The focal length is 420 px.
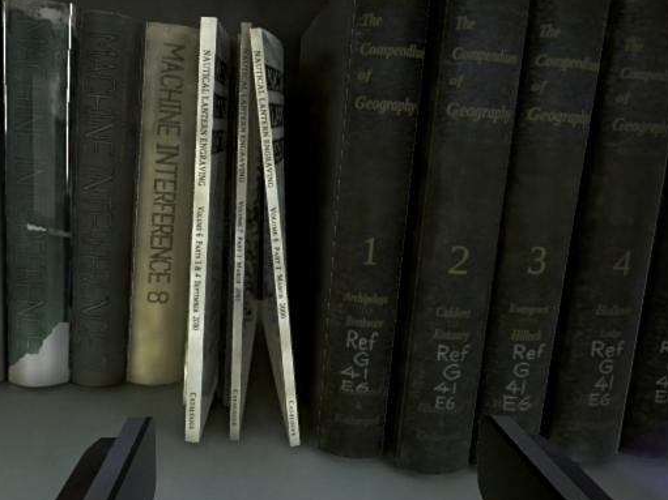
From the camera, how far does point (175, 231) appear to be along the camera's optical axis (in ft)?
0.913

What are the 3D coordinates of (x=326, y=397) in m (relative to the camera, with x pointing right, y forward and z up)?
(-0.010, 0.272, -0.084)

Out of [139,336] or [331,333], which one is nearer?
[331,333]

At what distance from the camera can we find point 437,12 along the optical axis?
222 mm

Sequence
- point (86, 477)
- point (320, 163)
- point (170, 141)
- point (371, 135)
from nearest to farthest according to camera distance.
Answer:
point (86, 477) < point (371, 135) < point (170, 141) < point (320, 163)

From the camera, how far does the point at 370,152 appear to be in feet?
0.754

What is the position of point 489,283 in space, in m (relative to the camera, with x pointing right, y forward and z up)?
(0.082, 0.261, -0.015)

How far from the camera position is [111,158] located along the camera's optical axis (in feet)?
0.814

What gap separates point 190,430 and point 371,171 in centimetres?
18.7

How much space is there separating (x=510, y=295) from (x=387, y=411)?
0.346 ft

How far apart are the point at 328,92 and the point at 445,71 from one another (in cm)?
7.9

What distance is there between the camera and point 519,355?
27.7 cm

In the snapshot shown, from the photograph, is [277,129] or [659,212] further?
[659,212]

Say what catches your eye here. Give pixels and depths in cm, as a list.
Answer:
- dark green book (26, 37): 21.4 cm
- black book (350, 272): 24.9 cm

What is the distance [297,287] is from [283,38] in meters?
0.253

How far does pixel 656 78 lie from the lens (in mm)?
256

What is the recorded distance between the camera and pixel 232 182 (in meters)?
0.267

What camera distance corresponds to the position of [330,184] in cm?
26.1
